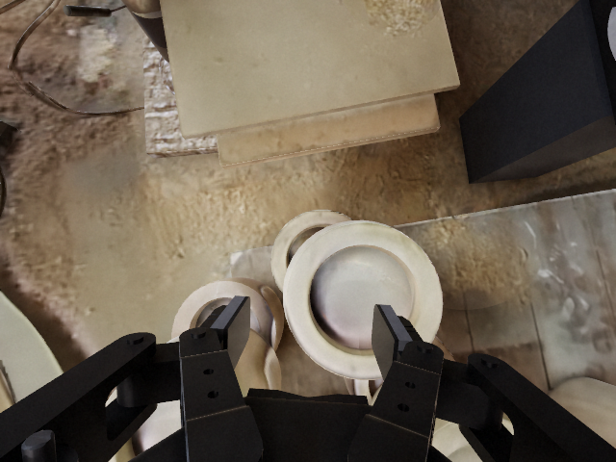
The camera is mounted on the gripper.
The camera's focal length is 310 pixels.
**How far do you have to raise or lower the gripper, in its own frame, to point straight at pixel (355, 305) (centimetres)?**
down: 3.8cm

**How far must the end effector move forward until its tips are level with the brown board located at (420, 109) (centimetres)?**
23.6cm

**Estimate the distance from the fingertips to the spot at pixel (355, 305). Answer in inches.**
4.9in

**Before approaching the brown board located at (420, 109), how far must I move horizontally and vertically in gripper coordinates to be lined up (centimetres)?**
right: 11.8cm, up: 14.8cm

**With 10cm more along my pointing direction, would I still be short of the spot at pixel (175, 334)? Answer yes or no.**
yes

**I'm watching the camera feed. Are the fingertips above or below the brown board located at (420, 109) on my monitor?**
below

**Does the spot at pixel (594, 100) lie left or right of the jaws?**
right

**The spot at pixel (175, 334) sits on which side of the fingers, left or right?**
left

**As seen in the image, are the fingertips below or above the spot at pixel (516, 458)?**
above

